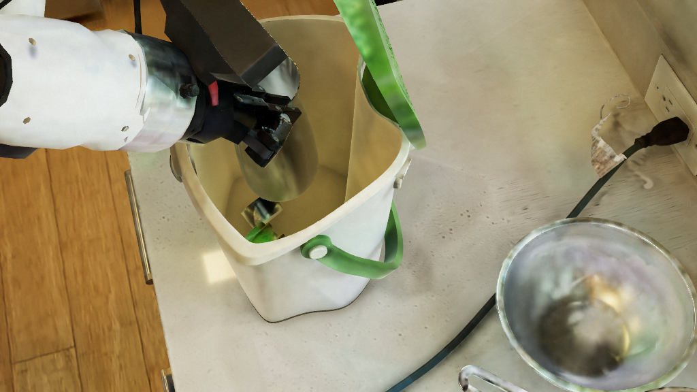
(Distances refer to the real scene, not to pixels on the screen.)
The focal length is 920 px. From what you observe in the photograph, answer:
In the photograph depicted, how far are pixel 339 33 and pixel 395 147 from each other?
0.487ft

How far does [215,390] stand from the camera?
94.2 cm

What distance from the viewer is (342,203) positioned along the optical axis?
3.474ft

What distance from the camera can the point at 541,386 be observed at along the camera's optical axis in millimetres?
938

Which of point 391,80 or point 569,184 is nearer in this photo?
point 391,80

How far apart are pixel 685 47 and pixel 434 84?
0.300 metres

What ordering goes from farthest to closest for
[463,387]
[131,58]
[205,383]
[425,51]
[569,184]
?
[425,51], [569,184], [205,383], [463,387], [131,58]

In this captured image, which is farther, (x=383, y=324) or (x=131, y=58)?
(x=383, y=324)

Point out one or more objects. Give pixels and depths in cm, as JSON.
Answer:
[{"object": "black power cable plug", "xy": [672, 133], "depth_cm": 104.0}, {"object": "steel container", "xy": [500, 384], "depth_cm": 82.2}, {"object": "steel bowl", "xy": [594, 278], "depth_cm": 99.1}]

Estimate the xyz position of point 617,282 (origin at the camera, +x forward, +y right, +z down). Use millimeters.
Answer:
(984, 286, 93)

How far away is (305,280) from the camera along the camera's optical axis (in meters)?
0.891

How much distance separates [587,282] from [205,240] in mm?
424

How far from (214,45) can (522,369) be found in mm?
485

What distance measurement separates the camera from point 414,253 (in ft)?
3.375

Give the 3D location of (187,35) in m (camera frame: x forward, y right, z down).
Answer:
(0.694, -0.121, -0.121)

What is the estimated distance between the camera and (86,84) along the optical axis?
1.962ft

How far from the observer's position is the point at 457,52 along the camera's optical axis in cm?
119.8

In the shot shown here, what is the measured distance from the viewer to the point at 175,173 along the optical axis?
873 millimetres
